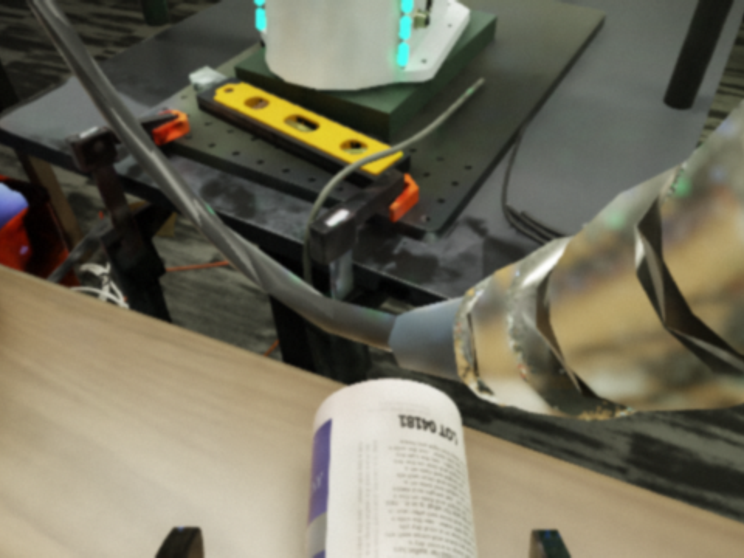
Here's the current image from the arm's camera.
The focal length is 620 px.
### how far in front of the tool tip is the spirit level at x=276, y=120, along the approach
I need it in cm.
38.4 centimetres.

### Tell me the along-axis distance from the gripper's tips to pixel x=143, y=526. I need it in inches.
0.8 inches.

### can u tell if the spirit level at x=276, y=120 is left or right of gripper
Left.

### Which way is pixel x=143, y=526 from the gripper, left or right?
Left.

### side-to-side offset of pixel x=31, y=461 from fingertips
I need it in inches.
Left: 4.6 inches.

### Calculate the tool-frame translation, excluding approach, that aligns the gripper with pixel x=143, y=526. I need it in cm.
Left: 7.2 centimetres / down: 1.3 centimetres.

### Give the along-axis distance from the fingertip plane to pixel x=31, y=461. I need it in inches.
1.6 inches.

